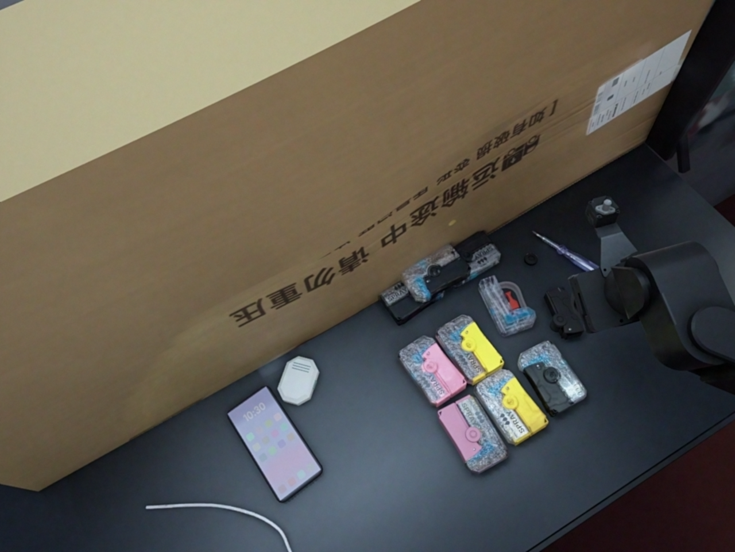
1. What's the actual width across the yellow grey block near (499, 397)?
2.3 inches
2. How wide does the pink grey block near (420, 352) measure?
2.2 inches
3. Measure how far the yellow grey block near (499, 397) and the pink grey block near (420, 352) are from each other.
4.8 inches
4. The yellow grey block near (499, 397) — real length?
3.6 inches
